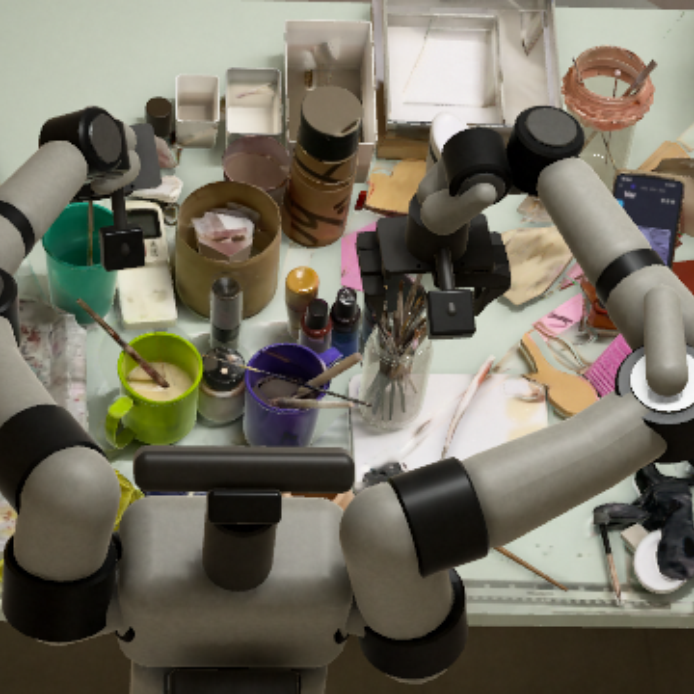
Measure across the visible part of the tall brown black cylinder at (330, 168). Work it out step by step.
True size ~ 6.9 cm
Opposite edges: (293, 161), (356, 174)
Size in the image = sqrt((356 - 293)**2 + (174 - 161)**2) = 64 px
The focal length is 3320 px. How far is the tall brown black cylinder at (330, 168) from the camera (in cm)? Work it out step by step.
Depth = focal length * true size / size in the image = 3320 * 6.9 / 64 = 357.9 cm
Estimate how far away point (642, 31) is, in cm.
381.7
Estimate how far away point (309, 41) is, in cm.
372.0
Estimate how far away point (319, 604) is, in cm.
279.1
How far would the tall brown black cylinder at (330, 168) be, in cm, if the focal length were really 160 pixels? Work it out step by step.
Depth = focal length * true size / size in the image = 160 * 6.9 / 64 = 17.2 cm
